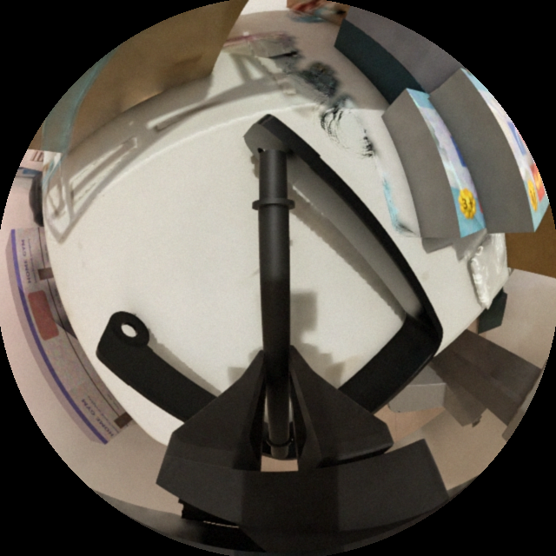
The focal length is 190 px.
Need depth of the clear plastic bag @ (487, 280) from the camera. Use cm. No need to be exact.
14 cm
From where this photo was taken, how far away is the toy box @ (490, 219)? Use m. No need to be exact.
0.09 m
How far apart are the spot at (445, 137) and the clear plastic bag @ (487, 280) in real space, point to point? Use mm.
186 mm
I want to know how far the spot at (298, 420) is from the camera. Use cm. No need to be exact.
8 cm
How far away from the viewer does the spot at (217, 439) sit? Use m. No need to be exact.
0.04 m
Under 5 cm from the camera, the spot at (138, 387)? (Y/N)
N
